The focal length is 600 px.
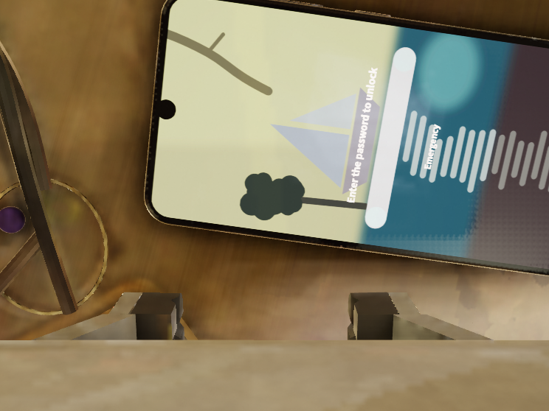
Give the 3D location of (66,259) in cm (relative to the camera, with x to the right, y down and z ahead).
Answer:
(-7.3, 1.9, 21.0)

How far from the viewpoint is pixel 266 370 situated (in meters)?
0.09

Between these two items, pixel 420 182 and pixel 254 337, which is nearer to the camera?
pixel 420 182

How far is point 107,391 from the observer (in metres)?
0.09

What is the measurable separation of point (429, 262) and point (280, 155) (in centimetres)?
6.6

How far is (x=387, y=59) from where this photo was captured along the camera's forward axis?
18.5cm

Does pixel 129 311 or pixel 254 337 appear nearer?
pixel 129 311

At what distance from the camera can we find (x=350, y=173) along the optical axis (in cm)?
19.3

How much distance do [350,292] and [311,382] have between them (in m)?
0.12

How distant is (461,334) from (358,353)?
3.7 cm

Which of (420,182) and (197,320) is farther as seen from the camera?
(197,320)

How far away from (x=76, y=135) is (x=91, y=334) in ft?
0.31

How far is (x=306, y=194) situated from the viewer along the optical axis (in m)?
0.19

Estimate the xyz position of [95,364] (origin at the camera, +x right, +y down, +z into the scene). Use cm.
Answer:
(-2.8, 2.5, 9.4)

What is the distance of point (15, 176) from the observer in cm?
20.4

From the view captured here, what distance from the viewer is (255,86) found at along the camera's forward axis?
0.19 m

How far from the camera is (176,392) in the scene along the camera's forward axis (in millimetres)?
87
